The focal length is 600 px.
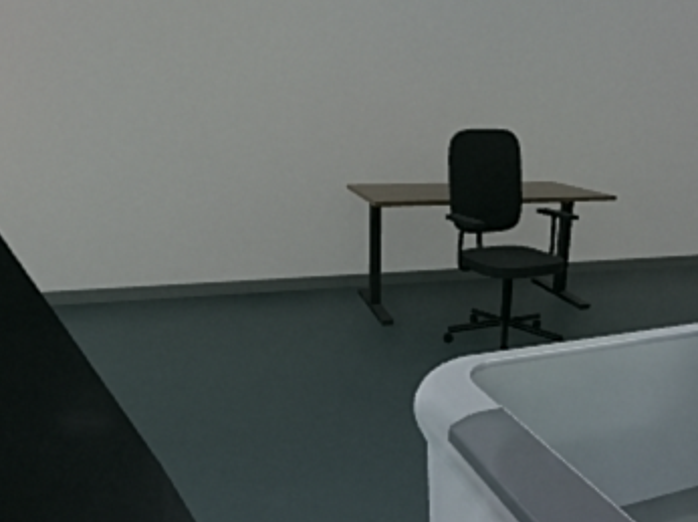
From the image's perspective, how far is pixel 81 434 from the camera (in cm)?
5.2

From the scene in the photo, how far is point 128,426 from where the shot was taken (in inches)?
2.33

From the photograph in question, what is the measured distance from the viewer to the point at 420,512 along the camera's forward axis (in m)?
1.833

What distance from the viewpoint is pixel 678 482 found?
323mm

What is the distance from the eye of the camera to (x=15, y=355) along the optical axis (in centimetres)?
4.4

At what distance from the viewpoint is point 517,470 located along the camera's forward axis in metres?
0.184

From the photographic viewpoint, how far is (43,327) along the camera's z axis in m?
0.047

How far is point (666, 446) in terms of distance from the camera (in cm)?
31.4
